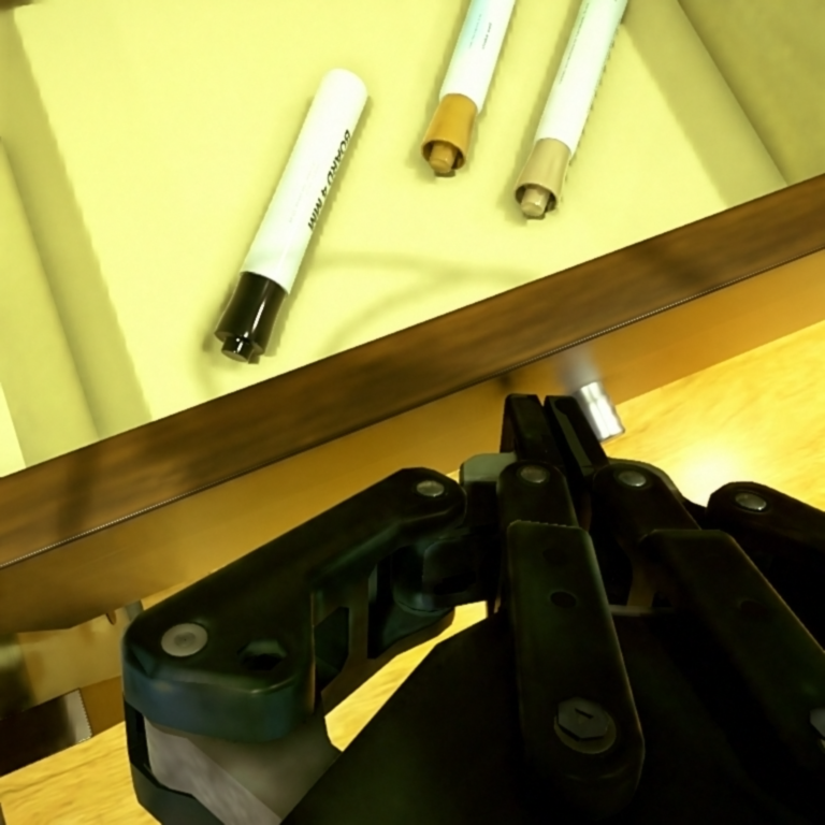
Compute the x-y correction (tool frame, no approach) needed to point the gripper at the board marker at pixel (308, 170).
A: left by 0.07 m and up by 0.05 m B: left by 0.07 m and down by 0.05 m C: right by 0.07 m and up by 0.05 m D: right by 0.07 m and down by 0.05 m
A
left/right distance from the fingertips to the white marker at pixel (587, 66)
A: right by 0.04 m B: left by 0.04 m
A
Which horizontal and vertical shift centers the end effector on the spot at pixel (725, 307)?
A: left by 0.05 m and up by 0.02 m B: left by 0.05 m and down by 0.02 m C: right by 0.05 m and down by 0.02 m D: right by 0.05 m and up by 0.02 m
D
